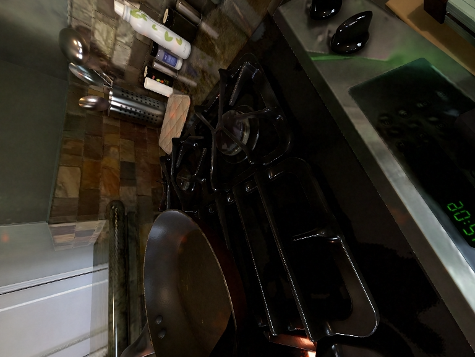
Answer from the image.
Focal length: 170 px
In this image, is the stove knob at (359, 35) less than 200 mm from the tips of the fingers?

no

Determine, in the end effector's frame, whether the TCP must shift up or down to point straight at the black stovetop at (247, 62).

up

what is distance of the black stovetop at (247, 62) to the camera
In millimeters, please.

276

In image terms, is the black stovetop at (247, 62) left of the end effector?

no

